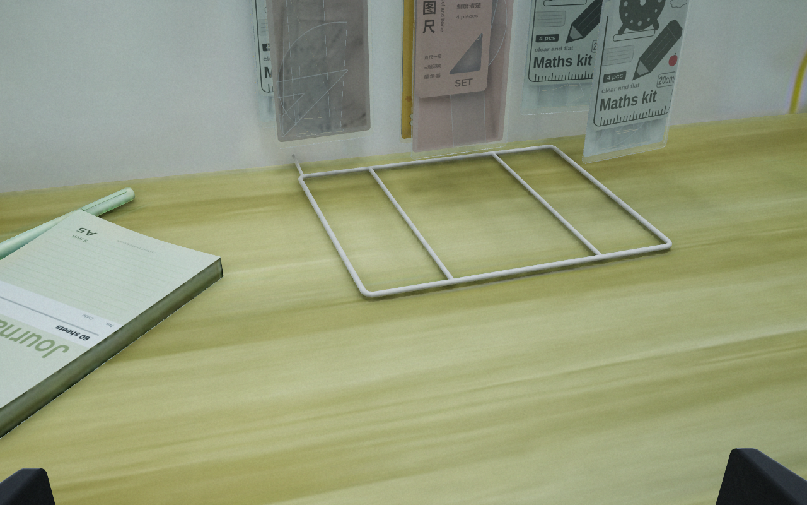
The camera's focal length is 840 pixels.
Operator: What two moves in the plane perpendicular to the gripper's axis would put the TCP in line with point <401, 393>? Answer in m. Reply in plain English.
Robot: Move the gripper 0.007m to the right and 0.243m down.
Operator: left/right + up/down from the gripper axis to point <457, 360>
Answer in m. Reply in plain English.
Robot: Move 0.043m to the right and 0.244m down.
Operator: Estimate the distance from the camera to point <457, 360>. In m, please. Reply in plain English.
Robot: 0.534m from the camera.
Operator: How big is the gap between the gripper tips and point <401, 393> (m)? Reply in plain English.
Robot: 0.396m from the fingertips.
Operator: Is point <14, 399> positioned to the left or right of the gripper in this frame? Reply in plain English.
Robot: It's left for point <14, 399>.
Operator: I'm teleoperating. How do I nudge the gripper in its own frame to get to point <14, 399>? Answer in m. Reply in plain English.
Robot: Using the gripper's own axes, the move from the fingertips to point <14, 399> is 0.209m to the left, 0.221m down and 0.286m forward.
